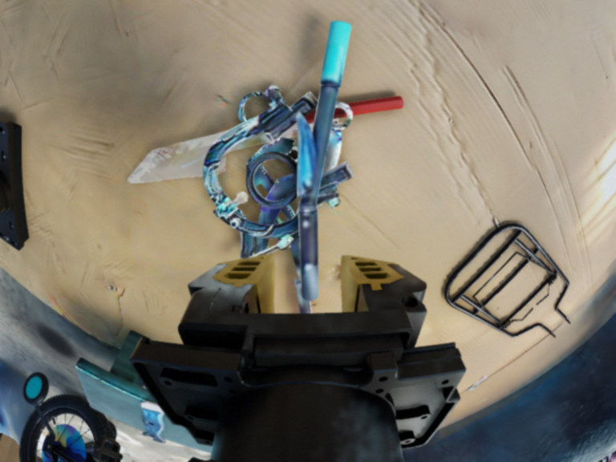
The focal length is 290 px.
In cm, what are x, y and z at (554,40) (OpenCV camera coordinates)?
(25.0, -19.3, 16.7)

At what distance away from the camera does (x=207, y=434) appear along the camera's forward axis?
0.294 ft

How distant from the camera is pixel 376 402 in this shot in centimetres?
6.7

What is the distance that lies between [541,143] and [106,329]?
26.46 inches

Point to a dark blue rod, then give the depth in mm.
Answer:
(341,30), 163 mm

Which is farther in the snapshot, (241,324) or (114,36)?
(114,36)

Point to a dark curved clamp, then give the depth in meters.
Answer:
[267, 121], 0.206 meters

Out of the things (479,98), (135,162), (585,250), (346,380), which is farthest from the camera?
(585,250)

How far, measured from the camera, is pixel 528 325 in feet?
1.26

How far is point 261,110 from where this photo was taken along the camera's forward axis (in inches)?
8.83

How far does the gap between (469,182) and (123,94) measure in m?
0.35

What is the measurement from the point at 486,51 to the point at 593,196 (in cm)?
26.8

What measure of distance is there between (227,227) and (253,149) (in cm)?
8.6

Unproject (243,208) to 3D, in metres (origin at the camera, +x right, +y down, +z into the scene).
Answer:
(-0.062, -0.021, 0.273)

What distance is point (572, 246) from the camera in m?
0.30

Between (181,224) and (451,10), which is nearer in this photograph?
(451,10)

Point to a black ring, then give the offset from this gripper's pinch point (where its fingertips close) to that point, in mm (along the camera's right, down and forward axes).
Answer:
(258,196), offset (-40, -49, 67)

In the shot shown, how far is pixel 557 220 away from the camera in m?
0.28

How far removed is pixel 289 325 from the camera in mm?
77

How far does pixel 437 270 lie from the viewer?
313 millimetres
